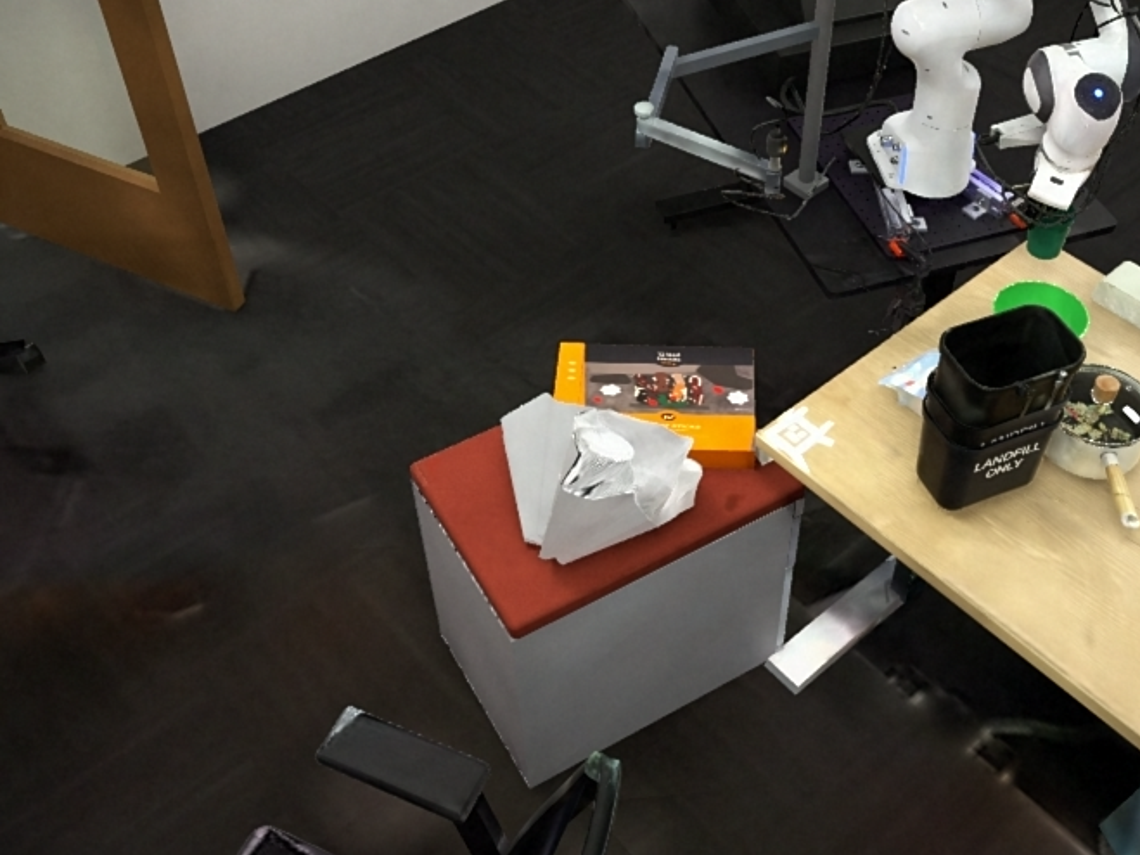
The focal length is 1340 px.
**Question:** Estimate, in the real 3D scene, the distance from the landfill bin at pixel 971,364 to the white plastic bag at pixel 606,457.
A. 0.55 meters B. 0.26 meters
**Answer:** A

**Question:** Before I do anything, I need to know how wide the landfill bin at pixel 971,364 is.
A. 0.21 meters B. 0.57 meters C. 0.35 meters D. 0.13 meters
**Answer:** A

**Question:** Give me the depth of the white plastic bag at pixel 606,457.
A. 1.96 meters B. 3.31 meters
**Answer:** A

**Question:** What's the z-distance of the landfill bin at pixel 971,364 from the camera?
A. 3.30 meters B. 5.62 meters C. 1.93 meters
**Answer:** C

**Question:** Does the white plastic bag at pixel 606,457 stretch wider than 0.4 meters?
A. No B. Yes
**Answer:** A

